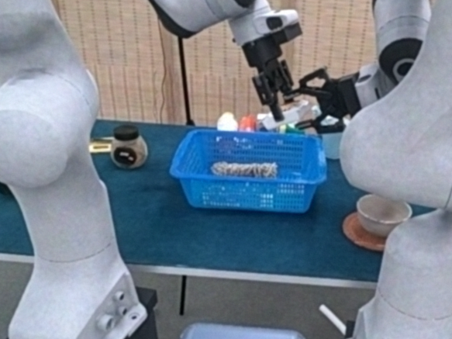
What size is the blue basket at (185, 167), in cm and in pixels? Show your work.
Real size ≈ 34.6 cm
Edge pixels: (171, 166), (326, 174)
Apparent size = sqrt((326 - 171)^2 + (174 - 166)^2) = 155 px
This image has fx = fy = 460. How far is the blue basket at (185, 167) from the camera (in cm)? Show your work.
Distance = focal length * real size / apparent size = 460 * 34.6 / 155 = 102.7 cm
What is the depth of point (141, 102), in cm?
209.2
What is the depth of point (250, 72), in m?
1.976
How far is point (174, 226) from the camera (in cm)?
100.2
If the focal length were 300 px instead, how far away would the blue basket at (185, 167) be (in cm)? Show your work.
Distance = focal length * real size / apparent size = 300 * 34.6 / 155 = 67.0 cm
